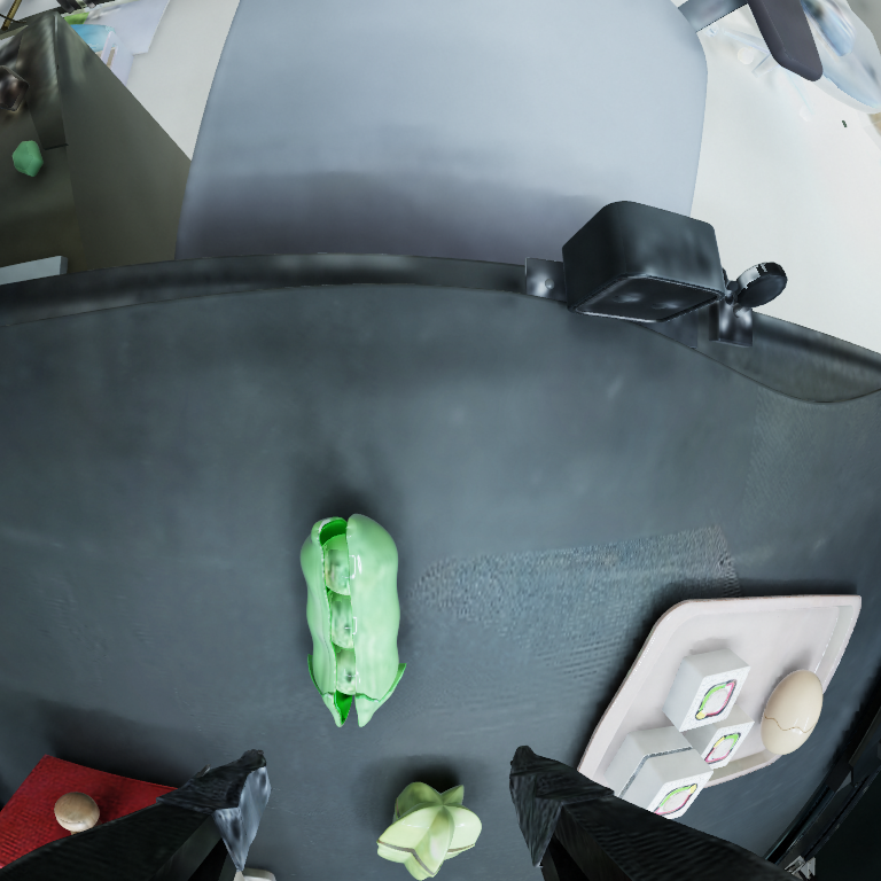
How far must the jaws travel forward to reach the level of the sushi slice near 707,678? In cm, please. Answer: It's 6.8 centimetres.
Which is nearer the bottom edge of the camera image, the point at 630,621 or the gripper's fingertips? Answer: The gripper's fingertips are nearer the bottom of the camera image than the point at 630,621.
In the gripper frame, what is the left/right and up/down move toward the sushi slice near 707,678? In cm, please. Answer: Shift 15.6 centimetres right and 4.9 centimetres down.
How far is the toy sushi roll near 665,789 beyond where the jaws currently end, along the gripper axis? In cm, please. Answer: 4.4 centimetres along the approach axis.
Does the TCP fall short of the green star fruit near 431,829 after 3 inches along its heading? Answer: Nope.
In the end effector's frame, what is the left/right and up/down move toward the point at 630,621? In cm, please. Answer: Shift 11.3 centimetres right and 2.1 centimetres down.
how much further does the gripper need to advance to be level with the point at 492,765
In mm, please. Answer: The point at 492,765: 87 millimetres.
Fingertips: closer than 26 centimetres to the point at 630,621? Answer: Yep.
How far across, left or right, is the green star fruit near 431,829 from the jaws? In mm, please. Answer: I'd say 21 millimetres right.
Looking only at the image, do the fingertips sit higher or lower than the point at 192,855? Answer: In the image, the fingertips appear higher than the point at 192,855.
